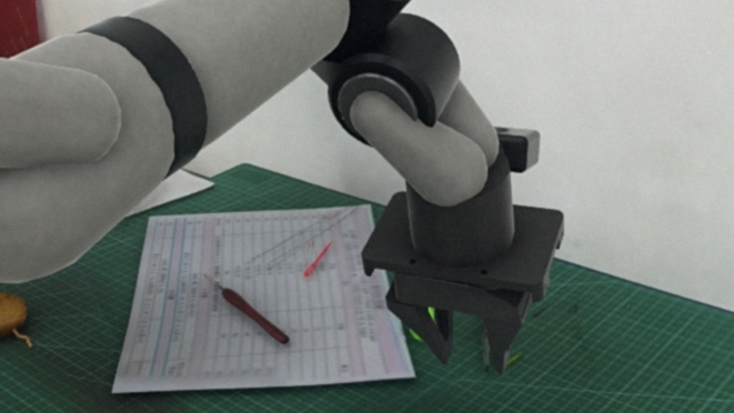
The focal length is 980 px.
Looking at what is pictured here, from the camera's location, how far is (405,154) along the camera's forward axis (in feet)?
1.61

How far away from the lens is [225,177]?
104.1cm

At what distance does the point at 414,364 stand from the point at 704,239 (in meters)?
0.25

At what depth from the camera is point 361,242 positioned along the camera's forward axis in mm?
888

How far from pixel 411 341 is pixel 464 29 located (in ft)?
0.91

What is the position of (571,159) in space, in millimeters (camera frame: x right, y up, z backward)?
(168, 40, -823)

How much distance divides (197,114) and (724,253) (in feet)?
1.74

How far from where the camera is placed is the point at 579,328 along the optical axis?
29.74 inches

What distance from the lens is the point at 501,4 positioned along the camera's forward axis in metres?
0.81

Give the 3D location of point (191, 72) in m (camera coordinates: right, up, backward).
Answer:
(-0.064, 0.049, -0.352)

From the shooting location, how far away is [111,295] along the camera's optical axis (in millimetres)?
813

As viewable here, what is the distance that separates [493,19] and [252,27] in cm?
47.1

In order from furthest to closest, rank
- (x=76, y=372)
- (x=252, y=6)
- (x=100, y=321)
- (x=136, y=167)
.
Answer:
(x=100, y=321) → (x=76, y=372) → (x=252, y=6) → (x=136, y=167)

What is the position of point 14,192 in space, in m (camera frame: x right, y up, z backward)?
(-0.106, 0.004, -0.291)

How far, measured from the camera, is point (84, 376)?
70.4 centimetres

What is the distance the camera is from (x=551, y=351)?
72.7 cm

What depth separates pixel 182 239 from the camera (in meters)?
0.89

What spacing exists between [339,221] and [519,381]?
0.28 metres

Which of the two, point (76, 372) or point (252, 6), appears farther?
point (76, 372)

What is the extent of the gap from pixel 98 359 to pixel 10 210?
0.46 m

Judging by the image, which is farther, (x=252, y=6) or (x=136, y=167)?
(x=252, y=6)

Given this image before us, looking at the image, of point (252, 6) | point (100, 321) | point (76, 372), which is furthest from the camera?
point (100, 321)
